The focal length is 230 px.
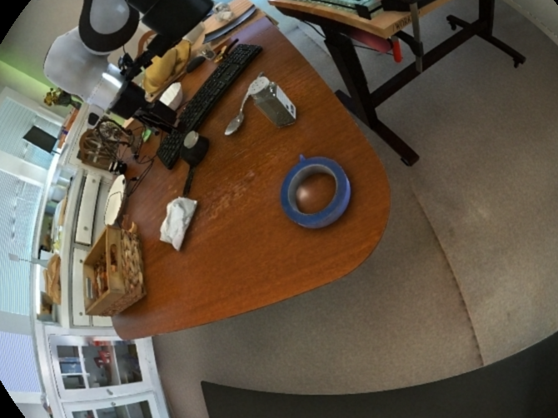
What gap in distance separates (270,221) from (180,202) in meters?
0.222

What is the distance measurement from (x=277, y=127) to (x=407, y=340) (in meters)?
0.993

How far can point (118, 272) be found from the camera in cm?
49.6

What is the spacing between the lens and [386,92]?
887 mm

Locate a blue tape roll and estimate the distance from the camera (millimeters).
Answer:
[326, 216], 316 millimeters

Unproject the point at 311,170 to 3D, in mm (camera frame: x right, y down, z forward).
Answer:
(52, -62, 362)

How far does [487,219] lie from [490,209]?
5.2cm

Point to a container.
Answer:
(273, 97)

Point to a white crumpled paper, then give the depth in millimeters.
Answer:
(170, 226), 459 millimeters

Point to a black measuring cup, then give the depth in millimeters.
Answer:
(200,147), 529 millimeters

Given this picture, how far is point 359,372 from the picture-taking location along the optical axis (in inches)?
33.47

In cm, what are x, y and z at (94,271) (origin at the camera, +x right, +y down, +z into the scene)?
(-68.8, 22.7, 65.1)

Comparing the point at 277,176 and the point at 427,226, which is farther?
the point at 427,226

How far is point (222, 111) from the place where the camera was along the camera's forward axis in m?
0.567

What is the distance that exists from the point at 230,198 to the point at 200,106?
0.335m

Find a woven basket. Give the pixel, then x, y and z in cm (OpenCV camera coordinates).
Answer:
(118, 253), at (-44.2, 11.9, 52.6)

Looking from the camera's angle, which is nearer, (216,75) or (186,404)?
(216,75)

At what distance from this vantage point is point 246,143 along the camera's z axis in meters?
0.478

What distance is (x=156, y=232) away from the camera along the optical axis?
1.897 feet

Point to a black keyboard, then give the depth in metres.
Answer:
[213,88], 0.597 metres

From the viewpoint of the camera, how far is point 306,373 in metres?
0.973

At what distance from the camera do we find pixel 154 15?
73 mm

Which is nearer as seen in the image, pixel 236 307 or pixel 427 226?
pixel 236 307
